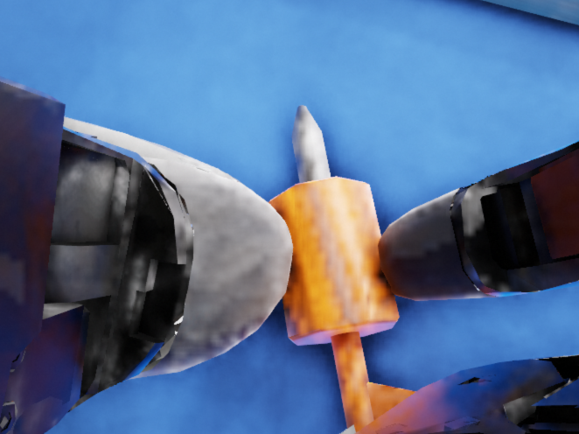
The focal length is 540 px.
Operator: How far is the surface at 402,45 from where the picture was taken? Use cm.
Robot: 12.4 centimeters
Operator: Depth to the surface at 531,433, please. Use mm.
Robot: 40 millimeters
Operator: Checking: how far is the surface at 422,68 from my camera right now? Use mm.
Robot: 122 millimeters
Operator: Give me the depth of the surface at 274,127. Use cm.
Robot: 12.1 centimeters
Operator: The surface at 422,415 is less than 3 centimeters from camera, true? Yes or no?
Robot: no
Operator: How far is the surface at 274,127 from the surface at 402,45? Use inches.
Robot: 1.4 inches
